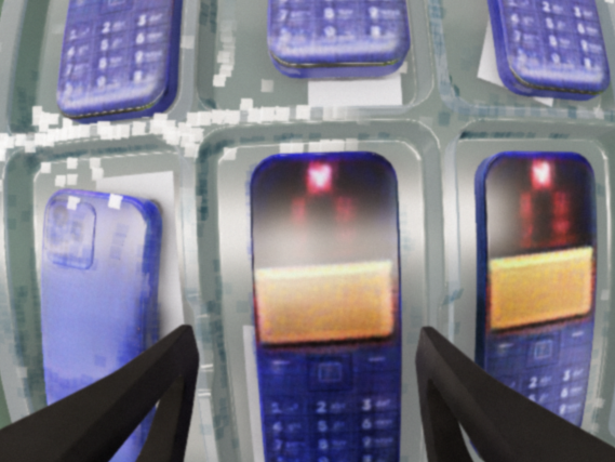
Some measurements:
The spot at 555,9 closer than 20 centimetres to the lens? yes
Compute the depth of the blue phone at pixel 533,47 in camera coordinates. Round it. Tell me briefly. The depth is 14 centimetres.
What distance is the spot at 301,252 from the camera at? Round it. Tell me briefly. About 14 centimetres.
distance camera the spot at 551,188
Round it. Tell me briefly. Somewhere near 14 centimetres.
